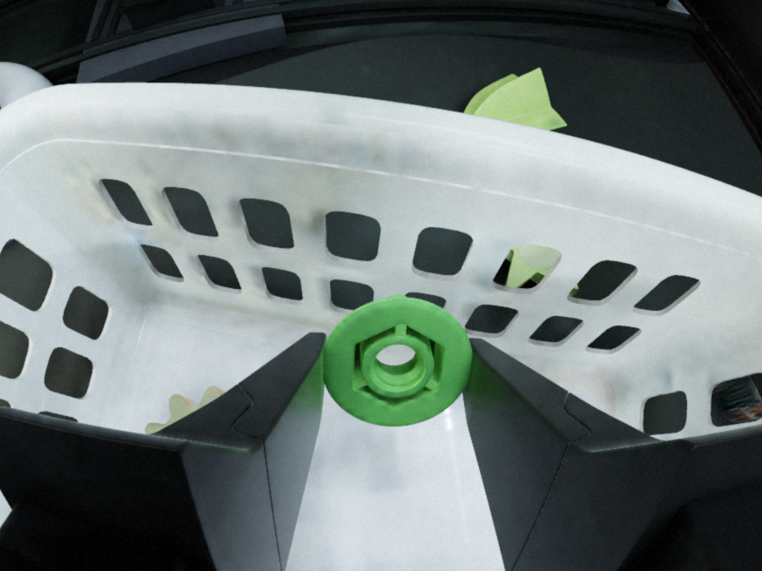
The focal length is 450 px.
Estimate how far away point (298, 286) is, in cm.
19.9
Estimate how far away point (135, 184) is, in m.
0.120
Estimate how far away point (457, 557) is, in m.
0.152
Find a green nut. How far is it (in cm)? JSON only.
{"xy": [387, 401], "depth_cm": 10.6}
